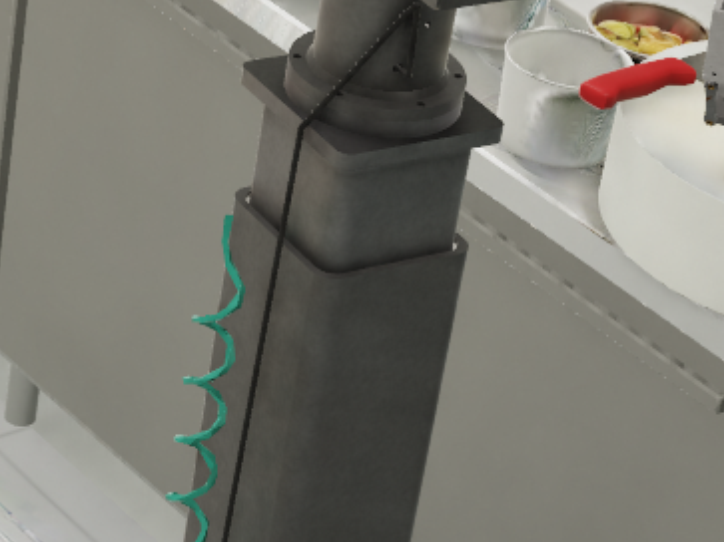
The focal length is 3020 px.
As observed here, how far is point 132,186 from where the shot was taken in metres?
3.347

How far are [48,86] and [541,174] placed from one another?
0.845m

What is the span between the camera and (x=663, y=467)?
2779 mm

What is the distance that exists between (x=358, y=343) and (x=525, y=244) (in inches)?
23.13

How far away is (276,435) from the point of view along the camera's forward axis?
7.673ft

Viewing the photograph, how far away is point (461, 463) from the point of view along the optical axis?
3.009 metres

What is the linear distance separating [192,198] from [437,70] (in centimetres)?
106.5

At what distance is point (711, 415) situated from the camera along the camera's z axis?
271.3 cm

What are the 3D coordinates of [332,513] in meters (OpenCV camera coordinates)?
(-0.023, 0.190, 2.380)

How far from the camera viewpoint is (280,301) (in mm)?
2298

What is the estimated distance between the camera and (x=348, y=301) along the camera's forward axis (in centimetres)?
226.7

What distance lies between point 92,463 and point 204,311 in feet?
1.695

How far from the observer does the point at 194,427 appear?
11.035 feet

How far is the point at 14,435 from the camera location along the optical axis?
12.385ft

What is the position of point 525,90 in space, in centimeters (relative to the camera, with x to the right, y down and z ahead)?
(15.0, -16.6, 276.1)

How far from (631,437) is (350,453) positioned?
0.518m

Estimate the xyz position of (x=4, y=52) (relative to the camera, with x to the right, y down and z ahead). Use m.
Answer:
(-0.409, -0.251, 3.486)
